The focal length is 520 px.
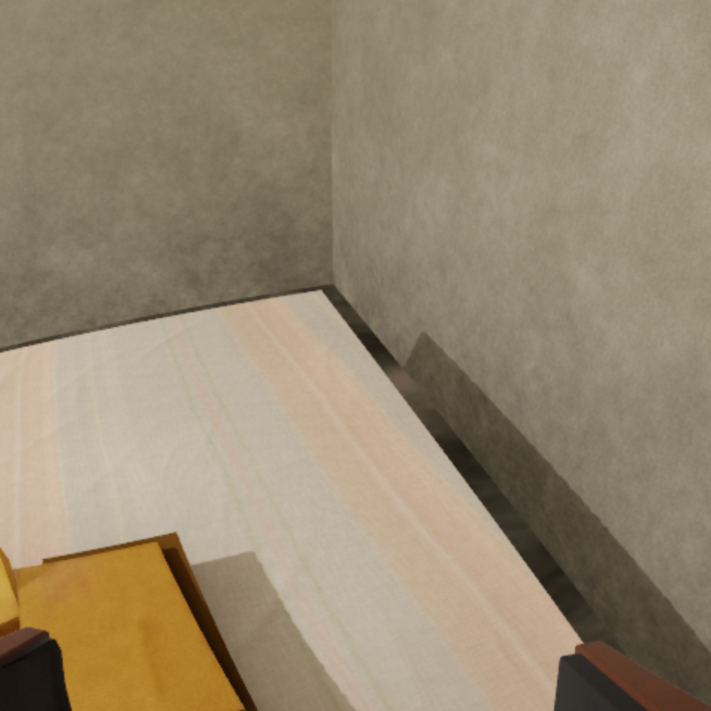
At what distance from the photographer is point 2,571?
0.454m

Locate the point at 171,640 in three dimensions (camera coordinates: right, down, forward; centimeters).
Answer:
(-17.0, 26.1, 41.1)

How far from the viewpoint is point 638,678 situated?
0.048 m

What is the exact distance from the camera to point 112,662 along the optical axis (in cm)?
38.3

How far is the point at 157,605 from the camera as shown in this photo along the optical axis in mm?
441

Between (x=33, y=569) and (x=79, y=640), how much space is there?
0.113m

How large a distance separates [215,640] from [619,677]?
0.472 m

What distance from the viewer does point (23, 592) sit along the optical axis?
1.418 ft

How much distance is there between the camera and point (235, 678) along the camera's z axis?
0.396 metres

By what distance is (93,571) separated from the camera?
467 mm

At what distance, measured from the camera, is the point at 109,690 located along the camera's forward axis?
1.175 ft

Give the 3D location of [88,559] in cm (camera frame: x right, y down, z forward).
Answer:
(-28.6, 21.6, 47.9)

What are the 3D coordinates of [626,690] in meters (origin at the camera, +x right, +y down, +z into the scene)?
(0.032, 0.039, 0.047)

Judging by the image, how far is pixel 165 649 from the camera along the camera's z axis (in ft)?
1.319
